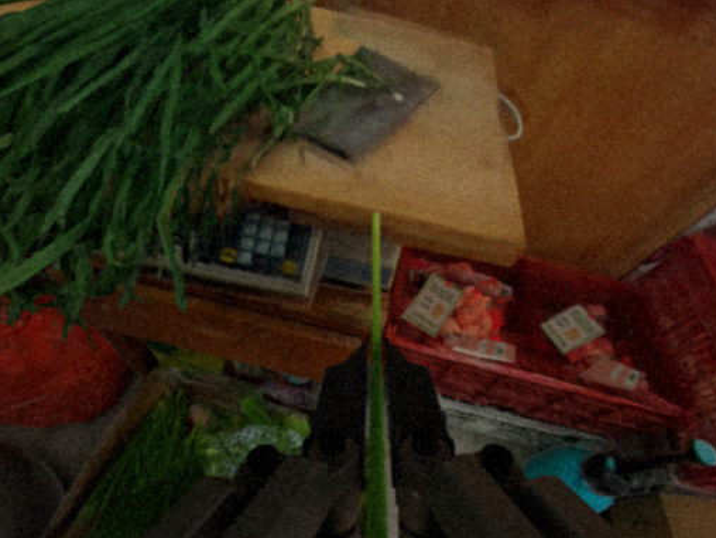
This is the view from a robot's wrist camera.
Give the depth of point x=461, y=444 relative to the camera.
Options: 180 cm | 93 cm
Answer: 93 cm
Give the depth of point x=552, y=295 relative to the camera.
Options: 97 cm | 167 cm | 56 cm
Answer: 97 cm
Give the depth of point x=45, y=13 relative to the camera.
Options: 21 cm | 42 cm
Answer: 21 cm
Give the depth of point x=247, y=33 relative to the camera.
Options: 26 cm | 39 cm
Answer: 26 cm
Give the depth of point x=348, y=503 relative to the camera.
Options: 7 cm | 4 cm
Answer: 7 cm
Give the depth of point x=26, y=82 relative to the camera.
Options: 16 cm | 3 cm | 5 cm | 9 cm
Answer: 16 cm
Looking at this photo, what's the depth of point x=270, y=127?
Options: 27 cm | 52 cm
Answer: 27 cm
